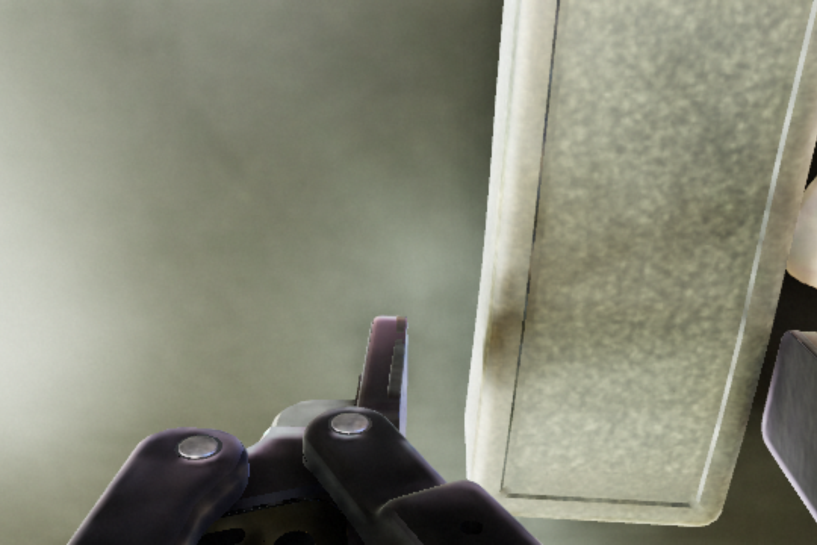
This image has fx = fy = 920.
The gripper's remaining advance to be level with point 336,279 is 1 inch.
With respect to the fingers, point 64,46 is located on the left.
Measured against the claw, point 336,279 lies left.
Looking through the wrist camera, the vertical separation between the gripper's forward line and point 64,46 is 2 inches up.
